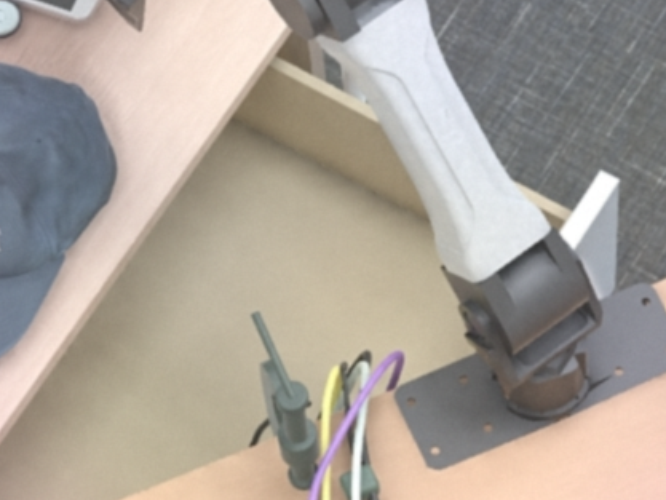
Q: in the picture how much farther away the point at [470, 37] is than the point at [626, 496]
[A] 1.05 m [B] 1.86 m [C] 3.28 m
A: [A] 1.05 m
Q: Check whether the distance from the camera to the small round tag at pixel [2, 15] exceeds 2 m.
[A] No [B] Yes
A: [B] Yes
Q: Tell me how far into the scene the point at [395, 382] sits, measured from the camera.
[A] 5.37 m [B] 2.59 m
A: [B] 2.59 m
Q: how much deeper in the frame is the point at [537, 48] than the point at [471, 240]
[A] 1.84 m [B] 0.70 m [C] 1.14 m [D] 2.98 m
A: [C] 1.14 m
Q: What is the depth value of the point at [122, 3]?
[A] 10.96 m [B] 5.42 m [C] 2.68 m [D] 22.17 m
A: [C] 2.68 m
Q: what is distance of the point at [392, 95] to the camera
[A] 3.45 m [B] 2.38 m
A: [B] 2.38 m
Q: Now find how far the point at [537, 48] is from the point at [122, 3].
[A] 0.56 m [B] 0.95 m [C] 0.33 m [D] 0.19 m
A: [B] 0.95 m
